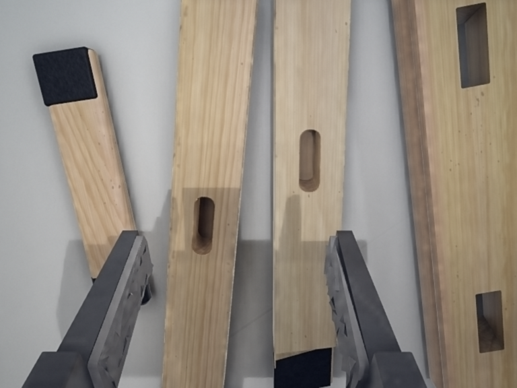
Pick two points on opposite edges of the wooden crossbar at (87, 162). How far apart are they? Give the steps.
Actual size ≈ 2.8 cm
Endpoints: (64, 168), (119, 155)
Apparent size = sqrt((119 - 64)^2 + (168 - 155)^2) = 57 px
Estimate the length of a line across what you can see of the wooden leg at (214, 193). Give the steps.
Actual size ≈ 3.4 cm
Endpoints: (171, 192), (240, 195)
Apparent size = sqrt((240 - 171)^2 + (195 - 192)^2) = 69 px
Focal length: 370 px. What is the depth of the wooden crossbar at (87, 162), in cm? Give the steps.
Depth = focal length * actual size / apparent size = 370 * 2.8 / 57 = 18.2 cm
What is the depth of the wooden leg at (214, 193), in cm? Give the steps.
Depth = focal length * actual size / apparent size = 370 * 3.4 / 69 = 18.2 cm
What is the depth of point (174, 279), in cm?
19.2
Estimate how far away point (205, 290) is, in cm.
19.3
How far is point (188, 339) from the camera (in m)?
0.20
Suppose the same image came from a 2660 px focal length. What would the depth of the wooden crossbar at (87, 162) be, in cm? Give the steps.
Depth = focal length * actual size / apparent size = 2660 * 2.8 / 57 = 130.7 cm
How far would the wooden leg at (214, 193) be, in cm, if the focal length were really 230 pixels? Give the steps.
Depth = focal length * actual size / apparent size = 230 * 3.4 / 69 = 11.3 cm
